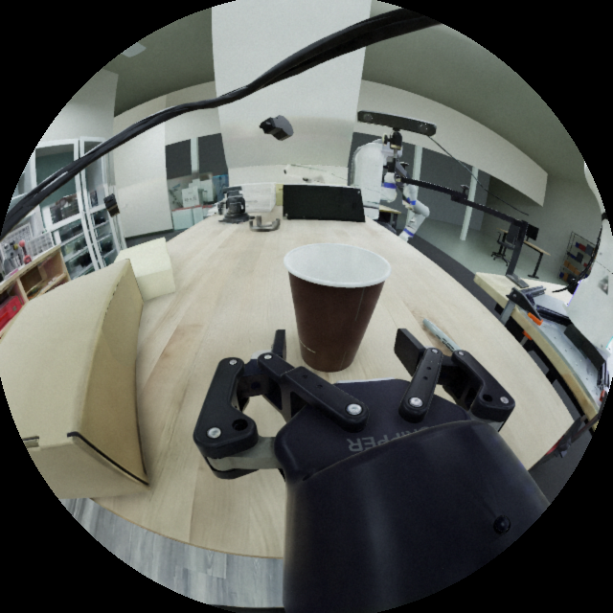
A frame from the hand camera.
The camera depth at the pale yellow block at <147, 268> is 30 centimetres.
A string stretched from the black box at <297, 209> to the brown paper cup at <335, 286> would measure 74 centimetres.
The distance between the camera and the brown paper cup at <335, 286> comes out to 14 centimetres.
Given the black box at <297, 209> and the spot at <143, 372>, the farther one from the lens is the black box at <297, 209>.
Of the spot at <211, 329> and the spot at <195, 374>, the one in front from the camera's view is the spot at <195, 374>.
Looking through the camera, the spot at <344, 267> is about 22 centimetres away.
